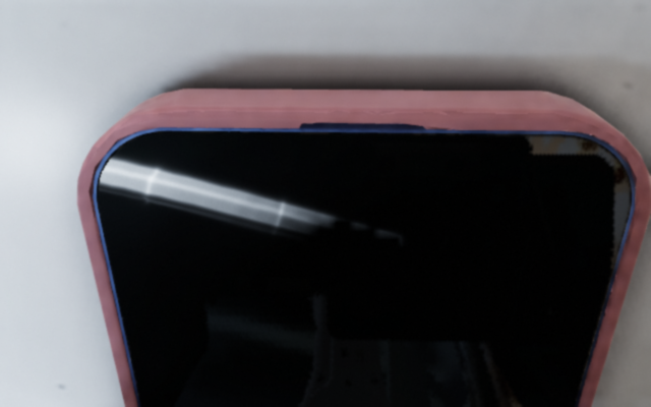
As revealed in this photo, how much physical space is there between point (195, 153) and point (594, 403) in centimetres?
8.6

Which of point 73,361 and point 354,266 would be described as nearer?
point 354,266

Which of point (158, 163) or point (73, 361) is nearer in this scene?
point (158, 163)

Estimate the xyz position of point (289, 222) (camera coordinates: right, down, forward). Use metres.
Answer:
(-0.005, 0.002, 0.072)

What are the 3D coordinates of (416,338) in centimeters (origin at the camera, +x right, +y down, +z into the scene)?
(1.3, 2.0, 8.0)

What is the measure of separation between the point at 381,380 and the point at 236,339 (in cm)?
2.3

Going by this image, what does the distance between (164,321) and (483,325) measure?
46 millimetres

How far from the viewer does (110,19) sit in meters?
0.073

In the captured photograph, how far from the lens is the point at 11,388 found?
104 mm

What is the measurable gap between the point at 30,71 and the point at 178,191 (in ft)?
0.095

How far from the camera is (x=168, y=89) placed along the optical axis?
0.077 m

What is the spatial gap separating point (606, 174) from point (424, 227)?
2.3 cm

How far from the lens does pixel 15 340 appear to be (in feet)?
0.324

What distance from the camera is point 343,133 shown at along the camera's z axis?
0.217ft

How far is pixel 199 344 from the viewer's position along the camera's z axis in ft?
0.269

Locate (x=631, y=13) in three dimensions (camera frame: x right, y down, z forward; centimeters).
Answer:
(4.0, -2.5, 7.1)

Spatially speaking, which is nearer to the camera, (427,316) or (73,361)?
(427,316)

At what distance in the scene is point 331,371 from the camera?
8.4 cm

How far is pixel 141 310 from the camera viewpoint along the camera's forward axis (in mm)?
79

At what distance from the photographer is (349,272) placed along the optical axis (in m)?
0.075
